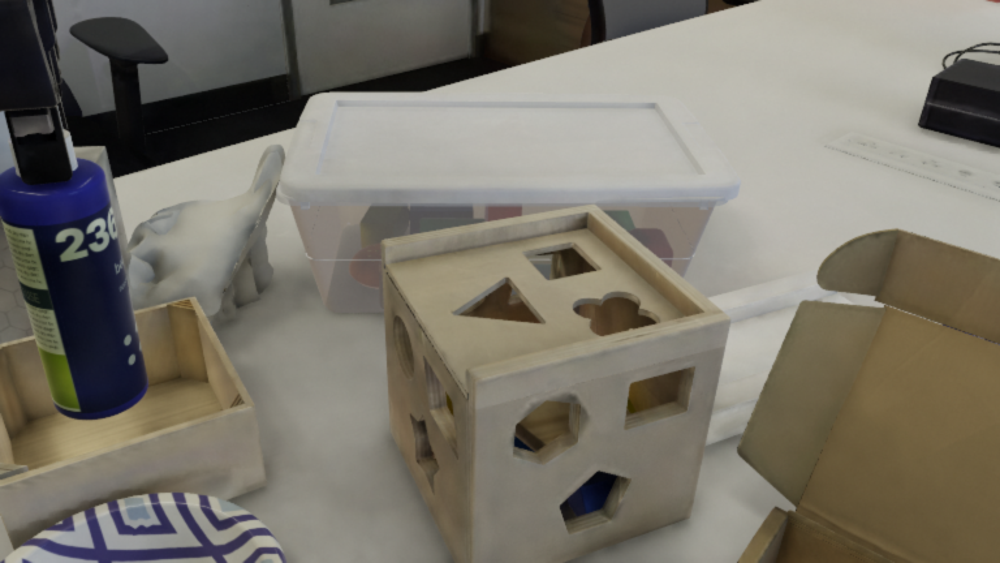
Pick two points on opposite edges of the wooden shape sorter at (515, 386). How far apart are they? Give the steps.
Real size ~ 19.6 cm
Endpoints: (388, 393), (719, 376)
Apparent size = sqrt((719 - 388)**2 + (393 - 376)**2) = 331 px
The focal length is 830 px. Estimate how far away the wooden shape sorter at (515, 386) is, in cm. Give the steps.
Distance = focal length * real size / apparent size = 830 * 19.6 / 331 = 49.1 cm
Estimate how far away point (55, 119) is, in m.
0.392
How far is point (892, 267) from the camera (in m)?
0.425
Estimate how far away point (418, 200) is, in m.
0.584
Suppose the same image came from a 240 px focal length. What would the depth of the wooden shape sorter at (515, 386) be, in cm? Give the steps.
Distance = focal length * real size / apparent size = 240 * 19.6 / 331 = 14.2 cm
